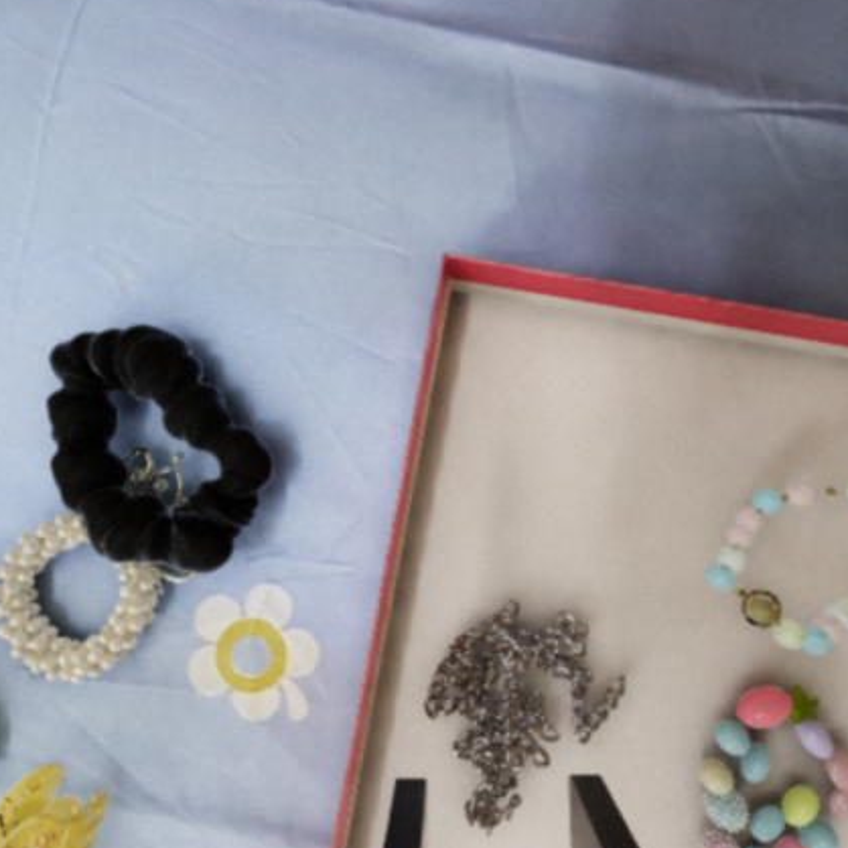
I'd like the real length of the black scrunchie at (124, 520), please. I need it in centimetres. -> 9 centimetres.
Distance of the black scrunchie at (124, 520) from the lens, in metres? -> 0.15 metres.
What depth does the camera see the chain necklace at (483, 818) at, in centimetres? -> 15 centimetres.
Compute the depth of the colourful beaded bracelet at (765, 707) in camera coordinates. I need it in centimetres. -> 16 centimetres.
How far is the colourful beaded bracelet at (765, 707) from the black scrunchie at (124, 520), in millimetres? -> 213 millimetres.
